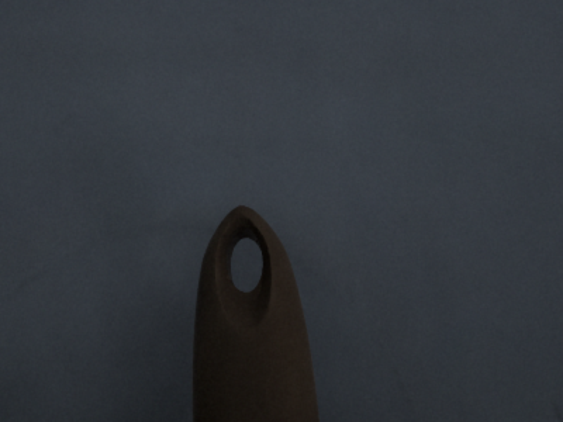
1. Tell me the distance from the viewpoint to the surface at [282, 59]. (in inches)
6.9in.
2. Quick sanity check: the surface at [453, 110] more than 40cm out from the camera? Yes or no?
No.
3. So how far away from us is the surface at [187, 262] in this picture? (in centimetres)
14.7cm.
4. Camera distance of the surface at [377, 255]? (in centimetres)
15.3cm.
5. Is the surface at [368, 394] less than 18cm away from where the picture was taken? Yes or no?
Yes.
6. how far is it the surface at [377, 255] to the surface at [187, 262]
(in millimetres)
64mm.
